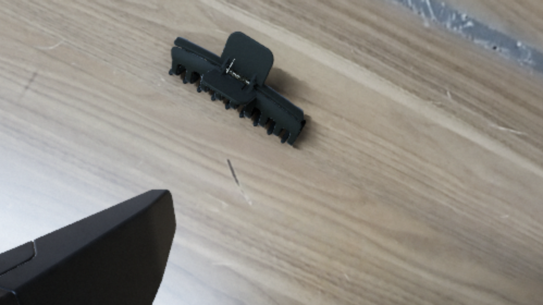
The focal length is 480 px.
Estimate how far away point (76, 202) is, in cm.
34.2
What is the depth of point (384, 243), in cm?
36.8
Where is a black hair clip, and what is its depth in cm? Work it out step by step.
Pixel: (242, 84)
Edge pixels: (179, 37), (303, 113)
Apparent size = √((303 - 179)² + (113 - 37)²) = 145 px
Physical size ≈ 10.2 cm
Depth = focal length × physical size / apparent size = 480 × 10.2 / 145 = 33.8 cm
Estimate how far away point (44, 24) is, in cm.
35.6
